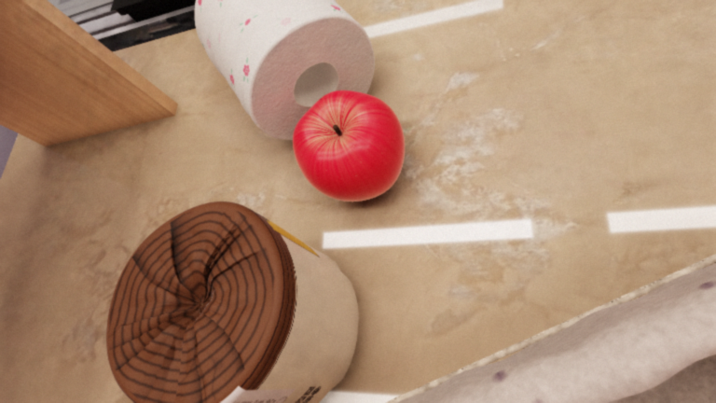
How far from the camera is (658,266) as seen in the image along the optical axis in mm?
253

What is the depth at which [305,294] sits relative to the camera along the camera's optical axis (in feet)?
0.75

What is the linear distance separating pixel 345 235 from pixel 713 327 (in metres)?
0.26

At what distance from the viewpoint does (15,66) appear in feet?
1.27

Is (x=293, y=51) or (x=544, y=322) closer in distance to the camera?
(x=544, y=322)

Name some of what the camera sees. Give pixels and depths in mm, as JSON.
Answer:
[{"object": "red apple", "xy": [346, 160], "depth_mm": 277}]

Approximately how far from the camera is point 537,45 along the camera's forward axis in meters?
0.34

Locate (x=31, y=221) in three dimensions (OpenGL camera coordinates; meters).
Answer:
(-0.361, -0.022, -0.476)

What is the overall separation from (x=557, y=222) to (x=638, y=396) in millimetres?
120

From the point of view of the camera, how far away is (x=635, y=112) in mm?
290

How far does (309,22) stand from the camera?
0.29 m

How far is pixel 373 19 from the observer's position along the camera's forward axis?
1.335 feet

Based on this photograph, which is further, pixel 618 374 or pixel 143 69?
pixel 143 69

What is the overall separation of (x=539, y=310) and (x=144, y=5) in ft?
1.78

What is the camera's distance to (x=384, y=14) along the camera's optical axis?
40.4 centimetres

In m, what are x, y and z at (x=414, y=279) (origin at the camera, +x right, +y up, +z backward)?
(0.039, -0.054, -0.301)

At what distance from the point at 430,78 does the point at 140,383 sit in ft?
0.96

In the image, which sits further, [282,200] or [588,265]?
[282,200]
